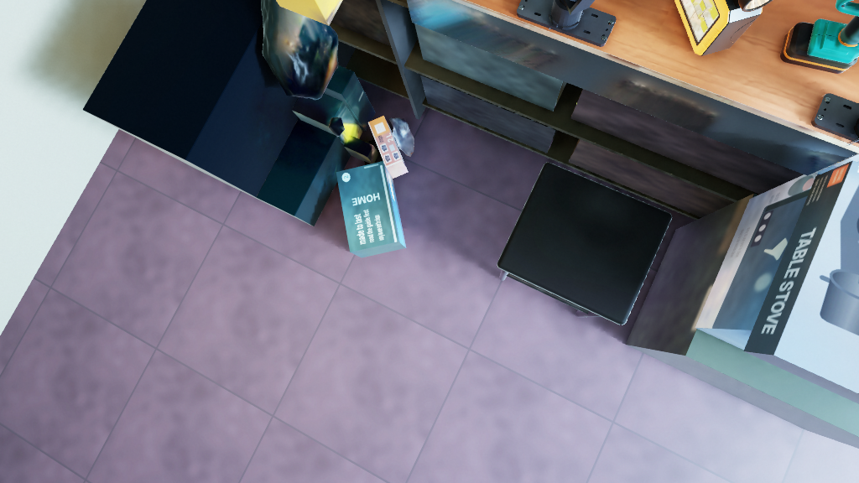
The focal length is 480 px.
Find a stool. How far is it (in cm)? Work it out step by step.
Pixel: (596, 233)
Opposite edges: (518, 218), (646, 275)
Size in the image = sqrt((646 - 518)**2 + (275 - 218)**2) = 140 px
Physical size ~ 38.6 cm
Depth = focal length * physical size / size in the image = 480 * 38.6 / 140 = 132.3 cm
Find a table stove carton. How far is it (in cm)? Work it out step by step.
Pixel: (755, 265)
Opposite edges: (719, 338), (786, 182)
Size in the image = sqrt((786 - 719)**2 + (338 - 182)**2) = 170 px
Physical size ~ 41.8 cm
Depth = focal length * physical size / size in the image = 480 * 41.8 / 170 = 118.0 cm
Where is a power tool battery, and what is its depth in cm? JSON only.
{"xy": [792, 54], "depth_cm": 92.5}
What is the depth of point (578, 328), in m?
1.88
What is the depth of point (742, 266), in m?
1.20
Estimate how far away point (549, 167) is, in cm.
141.0
